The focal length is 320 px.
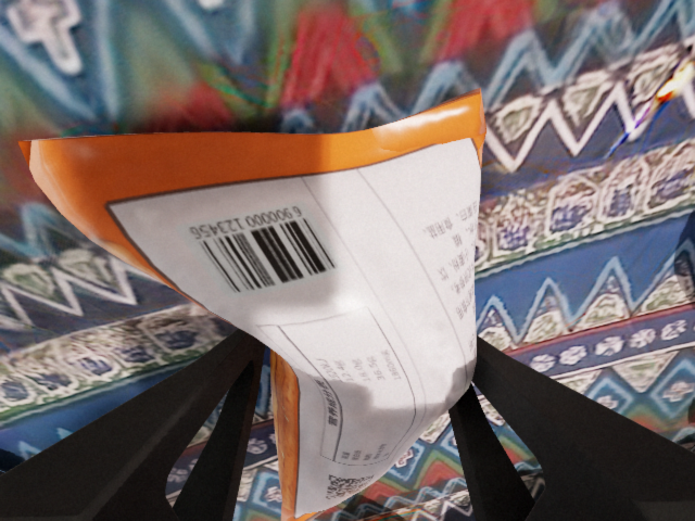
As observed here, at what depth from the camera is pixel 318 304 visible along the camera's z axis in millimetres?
65

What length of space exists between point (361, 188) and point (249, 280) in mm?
33

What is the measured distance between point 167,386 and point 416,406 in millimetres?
58

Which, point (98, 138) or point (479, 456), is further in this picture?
point (479, 456)

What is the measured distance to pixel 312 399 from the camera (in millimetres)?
90

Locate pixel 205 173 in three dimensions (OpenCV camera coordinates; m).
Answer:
(-0.028, -0.017, 0.063)

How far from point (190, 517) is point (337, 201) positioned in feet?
0.288

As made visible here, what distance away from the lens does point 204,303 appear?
6.6 cm

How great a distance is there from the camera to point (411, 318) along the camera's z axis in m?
0.069

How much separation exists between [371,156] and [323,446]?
8.4cm

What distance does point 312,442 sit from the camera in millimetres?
97

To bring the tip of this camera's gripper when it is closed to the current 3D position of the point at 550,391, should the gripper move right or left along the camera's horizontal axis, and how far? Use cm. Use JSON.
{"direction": "right", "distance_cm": 4.1}

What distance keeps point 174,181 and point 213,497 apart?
0.265 ft

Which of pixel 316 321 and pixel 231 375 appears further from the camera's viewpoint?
pixel 231 375

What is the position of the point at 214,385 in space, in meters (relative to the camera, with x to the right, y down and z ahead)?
(-0.032, 0.030, 0.076)

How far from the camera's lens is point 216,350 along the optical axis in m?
0.086

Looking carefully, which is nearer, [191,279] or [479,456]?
[191,279]

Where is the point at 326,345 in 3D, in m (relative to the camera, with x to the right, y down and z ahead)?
(-0.004, 0.018, 0.067)

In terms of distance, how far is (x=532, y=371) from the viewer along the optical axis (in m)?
0.073

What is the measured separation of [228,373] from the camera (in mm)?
84

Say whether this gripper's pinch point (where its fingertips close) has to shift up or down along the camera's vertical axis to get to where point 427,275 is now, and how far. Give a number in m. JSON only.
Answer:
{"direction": "up", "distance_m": 0.022}

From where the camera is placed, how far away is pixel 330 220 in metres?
0.069

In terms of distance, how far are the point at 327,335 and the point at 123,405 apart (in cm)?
4.2

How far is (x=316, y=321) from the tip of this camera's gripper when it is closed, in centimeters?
5.4

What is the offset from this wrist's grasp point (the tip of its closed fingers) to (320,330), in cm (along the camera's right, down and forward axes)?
(-0.6, -1.1, -5.1)
